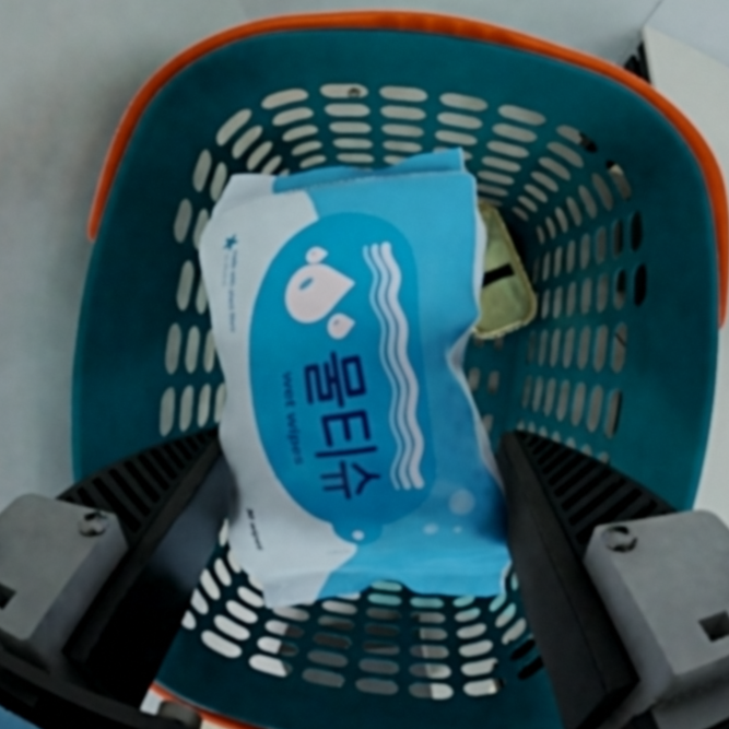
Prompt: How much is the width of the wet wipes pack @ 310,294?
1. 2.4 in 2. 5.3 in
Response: 1

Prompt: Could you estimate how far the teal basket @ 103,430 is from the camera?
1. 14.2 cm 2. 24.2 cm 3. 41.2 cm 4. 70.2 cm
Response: 1

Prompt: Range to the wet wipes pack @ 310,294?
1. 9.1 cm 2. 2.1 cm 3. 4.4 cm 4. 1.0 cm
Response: 1

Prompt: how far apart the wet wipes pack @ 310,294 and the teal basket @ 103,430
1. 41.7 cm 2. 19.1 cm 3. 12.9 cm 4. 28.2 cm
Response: 3

